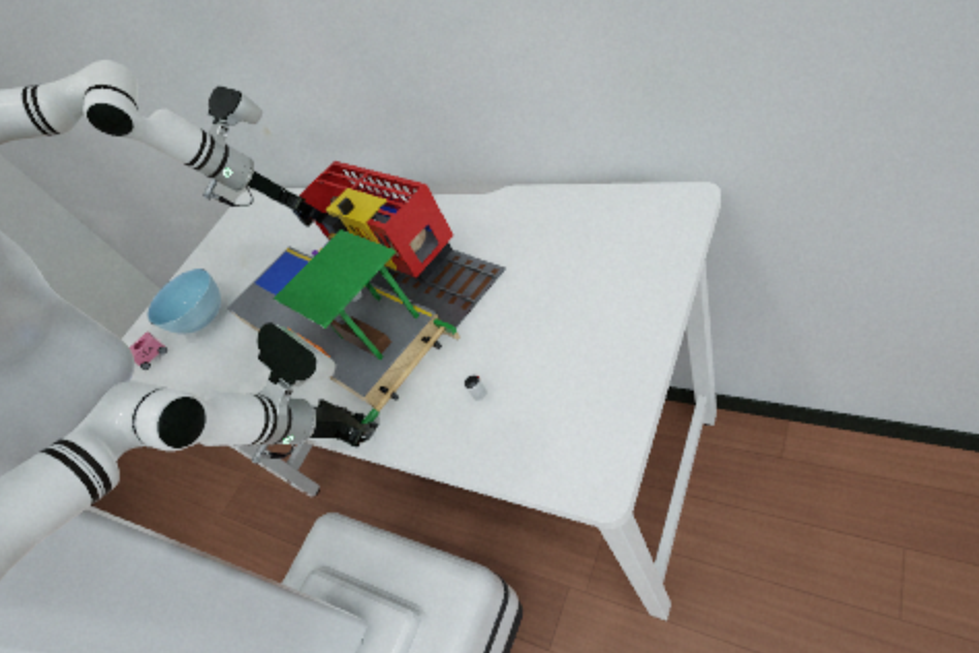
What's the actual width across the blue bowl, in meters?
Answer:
0.15 m
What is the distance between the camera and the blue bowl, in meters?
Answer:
1.23 m
